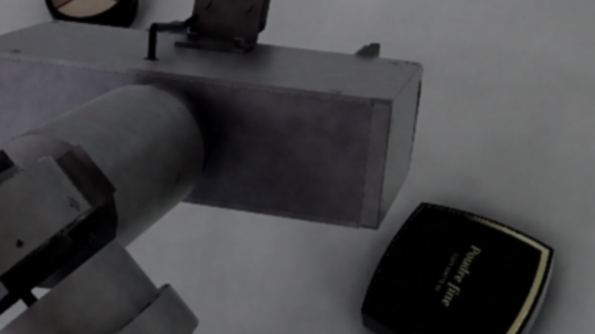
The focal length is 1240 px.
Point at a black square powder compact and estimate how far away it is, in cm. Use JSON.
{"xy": [467, 303], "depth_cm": 52.3}
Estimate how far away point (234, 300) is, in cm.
57.1
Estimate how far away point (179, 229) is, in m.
0.60
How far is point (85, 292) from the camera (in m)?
0.28
